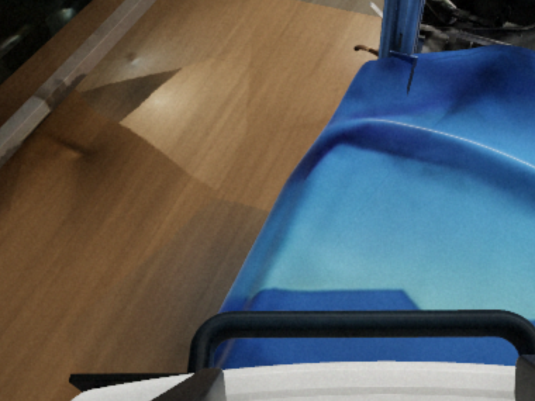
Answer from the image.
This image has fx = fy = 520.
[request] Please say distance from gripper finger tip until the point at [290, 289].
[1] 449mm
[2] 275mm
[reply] 2
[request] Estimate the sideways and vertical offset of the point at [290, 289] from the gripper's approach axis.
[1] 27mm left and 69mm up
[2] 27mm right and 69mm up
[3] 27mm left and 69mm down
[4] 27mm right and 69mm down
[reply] 3
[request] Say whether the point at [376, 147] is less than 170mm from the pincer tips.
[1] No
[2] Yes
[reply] 1
